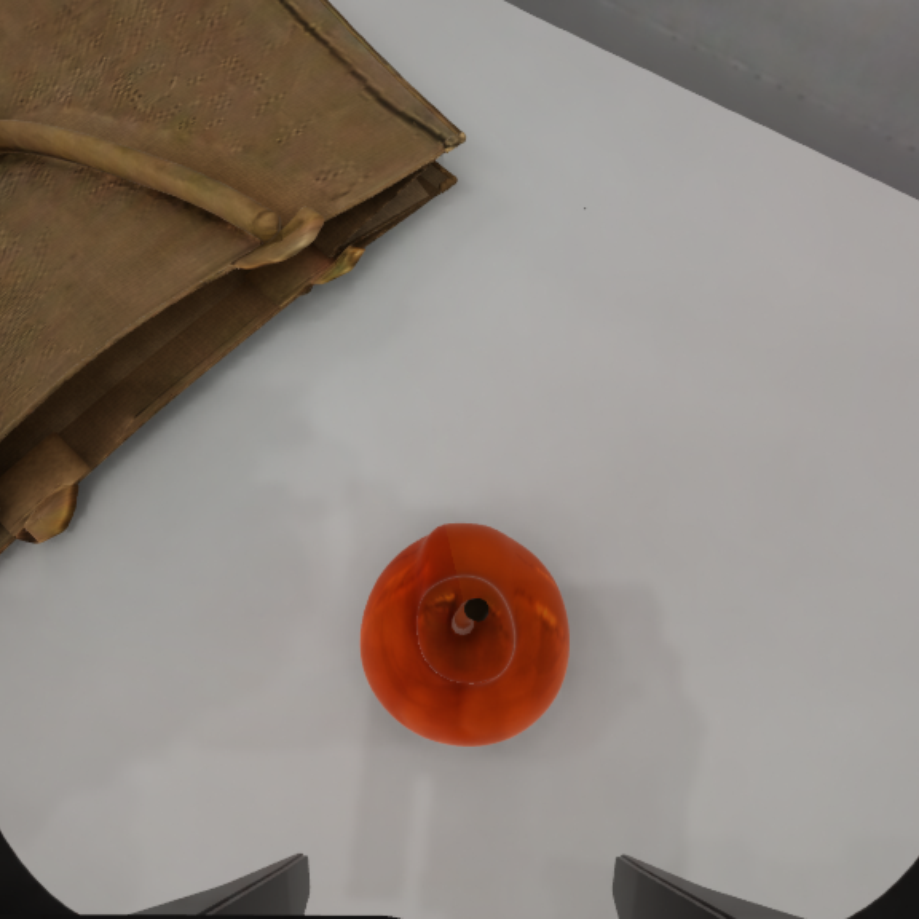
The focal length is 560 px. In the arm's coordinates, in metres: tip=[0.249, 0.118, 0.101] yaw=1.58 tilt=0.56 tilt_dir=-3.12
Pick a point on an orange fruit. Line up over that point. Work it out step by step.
Orange fruit: pixel (444, 607)
Where the gripper would land: (462, 772)
Error right in the picture ≈ -0.007 m
Error up in the picture ≈ 0.063 m
Picture right, in the arm's axes = (cos(yaw), sin(yaw)) = (cos(1.58), sin(1.58)) = (-0.009, 1.000)
Picture up, in the arm's axes = (-sin(yaw), cos(yaw)) = (-1.000, -0.009)
Move = error right * picture right + error up * picture up = -0.007 * (-0.009, 1.000) + 0.063 * (-1.000, -0.009) = (-0.063, -0.008) m
New position = tip + move = (0.249, 0.118) + (-0.063, -0.008) = (0.186, 0.110) m
Distance to move = sqrt((-0.063)^2 + (-0.008)^2) = 0.064 m
Lined up to begin with (within 0.02 m)? 0.064 >= 0.02, so no
